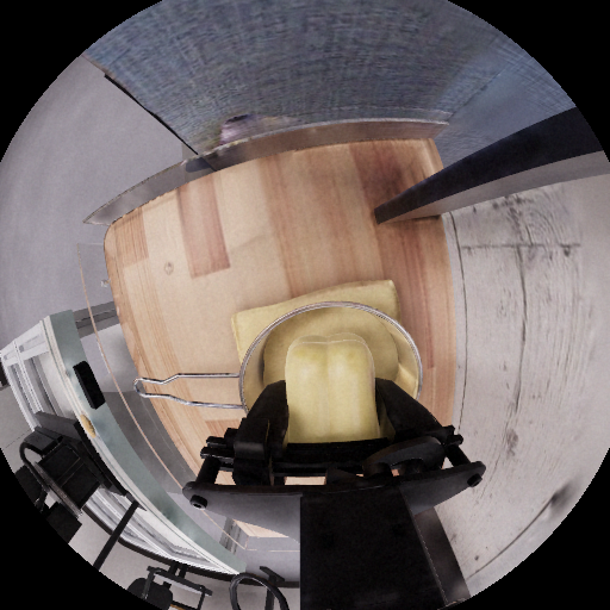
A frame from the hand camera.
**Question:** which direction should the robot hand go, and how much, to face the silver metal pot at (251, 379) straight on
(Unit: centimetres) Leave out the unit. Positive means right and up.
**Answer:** -4.4, +0.1

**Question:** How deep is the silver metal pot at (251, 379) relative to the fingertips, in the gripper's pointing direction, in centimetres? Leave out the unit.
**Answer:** 1.6

